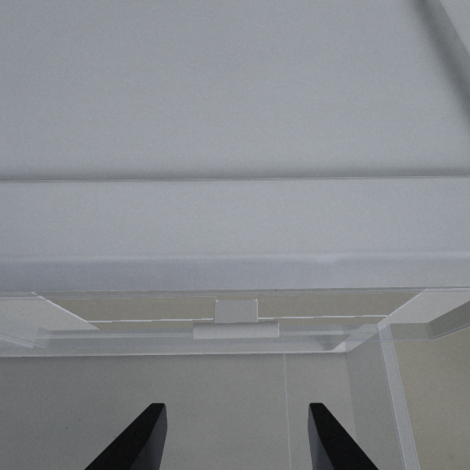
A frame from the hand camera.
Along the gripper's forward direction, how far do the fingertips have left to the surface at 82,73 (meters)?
0.019 meters

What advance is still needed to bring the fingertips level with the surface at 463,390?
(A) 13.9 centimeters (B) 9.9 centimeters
A

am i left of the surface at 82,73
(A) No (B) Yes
A

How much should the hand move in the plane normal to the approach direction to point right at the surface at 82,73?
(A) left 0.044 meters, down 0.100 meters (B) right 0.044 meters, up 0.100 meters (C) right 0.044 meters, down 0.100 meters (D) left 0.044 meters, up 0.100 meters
D

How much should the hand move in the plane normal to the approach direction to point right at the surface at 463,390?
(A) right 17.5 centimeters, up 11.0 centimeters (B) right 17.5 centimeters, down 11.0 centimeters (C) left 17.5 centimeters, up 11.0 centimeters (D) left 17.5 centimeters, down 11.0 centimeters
B

